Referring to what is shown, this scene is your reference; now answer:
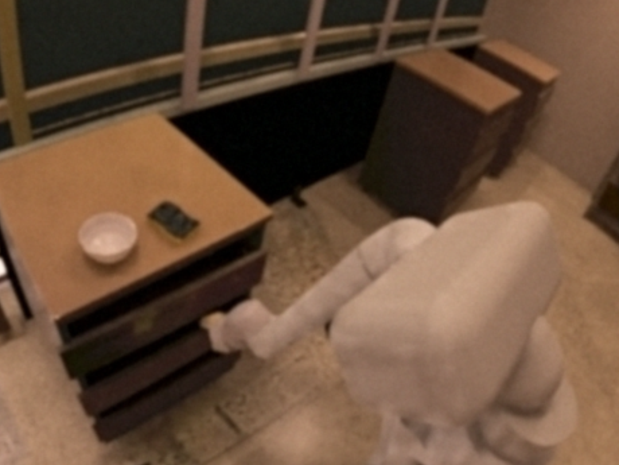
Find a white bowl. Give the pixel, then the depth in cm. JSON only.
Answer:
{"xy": [108, 247], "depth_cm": 88.4}

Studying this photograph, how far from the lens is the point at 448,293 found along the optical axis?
0.284m

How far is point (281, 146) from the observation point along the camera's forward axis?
7.190 ft

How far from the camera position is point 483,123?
6.682ft

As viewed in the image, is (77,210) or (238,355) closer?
(77,210)

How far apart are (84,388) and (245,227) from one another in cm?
59.4

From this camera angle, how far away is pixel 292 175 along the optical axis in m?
2.447

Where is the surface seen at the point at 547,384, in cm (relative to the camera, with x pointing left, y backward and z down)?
(-19.6, -31.5, 12.5)

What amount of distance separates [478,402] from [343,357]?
106mm

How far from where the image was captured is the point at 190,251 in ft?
3.116

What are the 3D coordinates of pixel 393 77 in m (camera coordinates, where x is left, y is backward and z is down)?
(-0.462, -2.231, -0.806)

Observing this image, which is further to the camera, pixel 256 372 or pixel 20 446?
pixel 256 372

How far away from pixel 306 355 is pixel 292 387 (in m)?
0.169

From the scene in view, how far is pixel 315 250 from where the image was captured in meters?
2.298

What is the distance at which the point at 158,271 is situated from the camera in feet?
2.946

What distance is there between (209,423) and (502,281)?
147.9 cm

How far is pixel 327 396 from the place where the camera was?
1.717 meters
